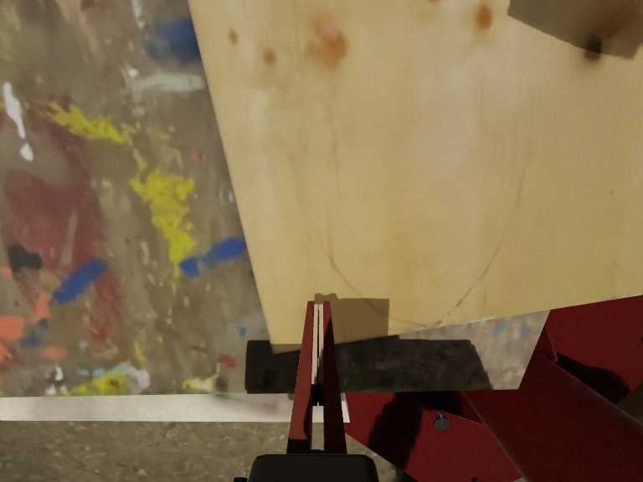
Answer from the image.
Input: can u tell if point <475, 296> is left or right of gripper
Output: Should be right.
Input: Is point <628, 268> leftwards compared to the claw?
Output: no
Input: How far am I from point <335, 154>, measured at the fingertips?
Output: roughly 89 mm
